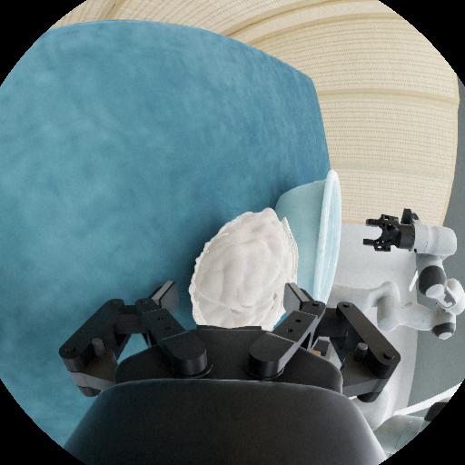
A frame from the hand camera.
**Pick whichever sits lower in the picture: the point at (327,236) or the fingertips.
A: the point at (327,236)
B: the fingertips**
B

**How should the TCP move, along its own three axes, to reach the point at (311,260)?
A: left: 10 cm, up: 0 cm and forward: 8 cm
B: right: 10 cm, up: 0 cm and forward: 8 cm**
B

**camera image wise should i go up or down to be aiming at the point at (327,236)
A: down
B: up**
B

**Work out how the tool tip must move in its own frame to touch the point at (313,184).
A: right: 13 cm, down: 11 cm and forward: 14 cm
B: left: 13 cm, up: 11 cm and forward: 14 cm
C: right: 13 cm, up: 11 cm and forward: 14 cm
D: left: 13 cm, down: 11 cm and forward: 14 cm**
C

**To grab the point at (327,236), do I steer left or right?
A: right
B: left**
A

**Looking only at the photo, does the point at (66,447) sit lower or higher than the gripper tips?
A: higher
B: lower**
B

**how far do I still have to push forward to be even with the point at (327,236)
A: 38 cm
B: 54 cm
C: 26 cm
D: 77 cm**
C

